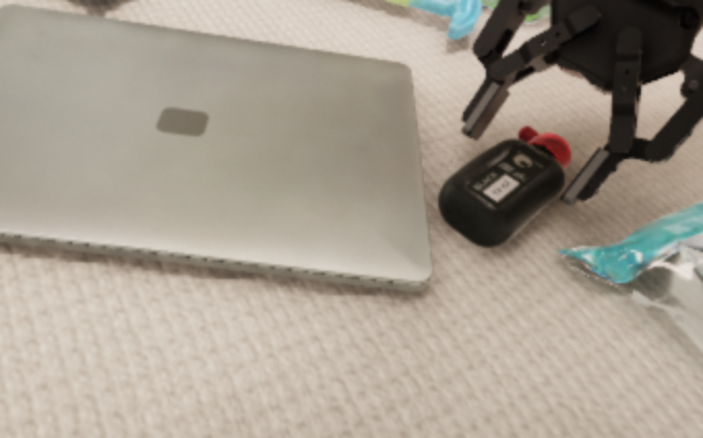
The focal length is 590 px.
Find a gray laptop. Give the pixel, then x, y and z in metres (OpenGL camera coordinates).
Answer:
(135, 164), at (-0.121, 0.031, -0.321)

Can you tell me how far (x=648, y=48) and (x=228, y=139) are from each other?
9.61 inches

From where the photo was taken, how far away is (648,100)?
498mm

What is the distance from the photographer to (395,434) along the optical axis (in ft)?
0.84

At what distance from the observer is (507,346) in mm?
300

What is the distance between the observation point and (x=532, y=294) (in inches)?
12.86

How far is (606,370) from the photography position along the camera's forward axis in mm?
300

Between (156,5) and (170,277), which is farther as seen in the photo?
(156,5)

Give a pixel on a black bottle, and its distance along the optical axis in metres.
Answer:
[515,168], 0.356 metres

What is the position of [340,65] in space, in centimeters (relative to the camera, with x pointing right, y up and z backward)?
(-1.0, 11.4, -42.8)

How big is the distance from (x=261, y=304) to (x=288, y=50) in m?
0.22

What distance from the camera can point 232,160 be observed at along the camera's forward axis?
0.34 metres

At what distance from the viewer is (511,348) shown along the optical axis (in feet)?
0.98

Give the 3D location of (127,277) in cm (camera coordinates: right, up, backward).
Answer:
(-11.2, -2.9, -28.8)

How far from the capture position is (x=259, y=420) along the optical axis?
25.1cm

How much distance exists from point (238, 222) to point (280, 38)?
222mm

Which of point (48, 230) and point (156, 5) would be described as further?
point (156, 5)

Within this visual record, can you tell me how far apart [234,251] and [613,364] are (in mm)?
199
